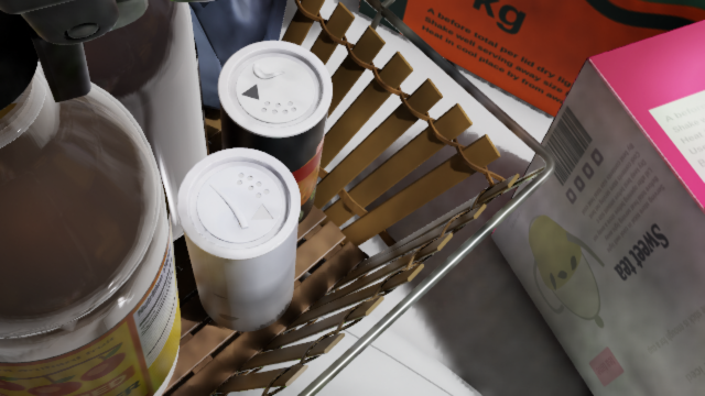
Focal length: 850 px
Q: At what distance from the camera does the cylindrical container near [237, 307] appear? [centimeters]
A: 33.0cm
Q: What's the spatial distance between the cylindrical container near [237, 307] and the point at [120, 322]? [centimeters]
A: 12.9cm
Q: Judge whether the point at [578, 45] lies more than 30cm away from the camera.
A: Yes
